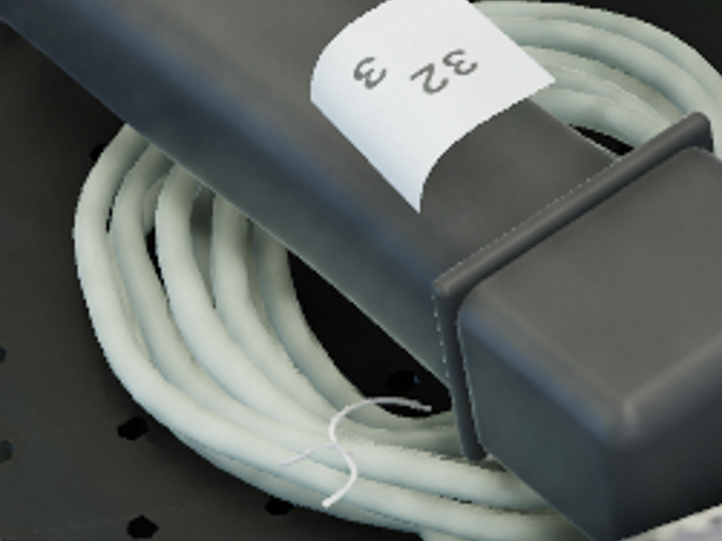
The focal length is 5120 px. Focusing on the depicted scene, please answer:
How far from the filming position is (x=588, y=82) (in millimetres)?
973

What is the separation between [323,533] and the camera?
3.026 feet

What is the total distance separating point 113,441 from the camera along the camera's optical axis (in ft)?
3.105

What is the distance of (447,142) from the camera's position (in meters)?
0.847

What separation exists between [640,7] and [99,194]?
116 mm

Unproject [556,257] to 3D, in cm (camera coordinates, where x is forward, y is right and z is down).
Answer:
(87.5, 3.3, -0.2)

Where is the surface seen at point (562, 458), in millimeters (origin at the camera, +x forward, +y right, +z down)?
(868, 34, 32)

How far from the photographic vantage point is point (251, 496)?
932mm

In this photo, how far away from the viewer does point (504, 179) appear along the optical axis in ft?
2.932

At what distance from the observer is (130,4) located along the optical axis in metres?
0.945

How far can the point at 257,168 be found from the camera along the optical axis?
92.5 centimetres

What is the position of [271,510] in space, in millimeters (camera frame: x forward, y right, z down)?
(934, -16, 44)

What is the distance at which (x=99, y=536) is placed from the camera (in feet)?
3.051
